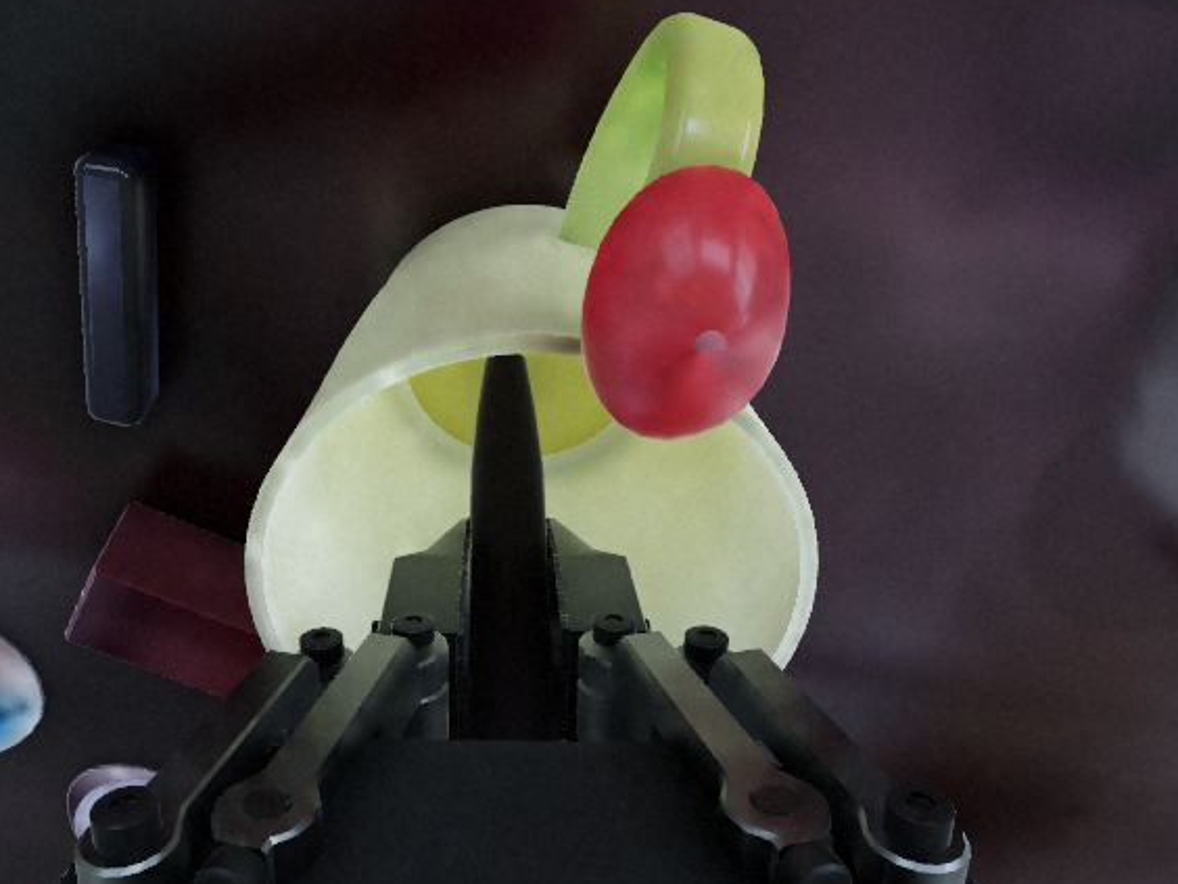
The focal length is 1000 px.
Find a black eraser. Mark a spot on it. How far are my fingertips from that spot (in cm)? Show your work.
Where the fingertips would meet: at (507, 527), depth ≈ 21.3 cm
Black eraser: at (126, 358), depth ≈ 23.0 cm
Ahead = object depth − fingertip depth = 23.0 − 21.3 = 1.7 cm
Right of the fingertips ≈ -8.7 cm
Down from the fingertips ≈ -3.7 cm
Total distance = √(ahead² + right² + down²) = √(1.7² + (-8.7)² + (-3.7)²) = 9.6 cm
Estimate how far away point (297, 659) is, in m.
0.129
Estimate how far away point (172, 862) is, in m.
0.097
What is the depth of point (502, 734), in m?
0.160
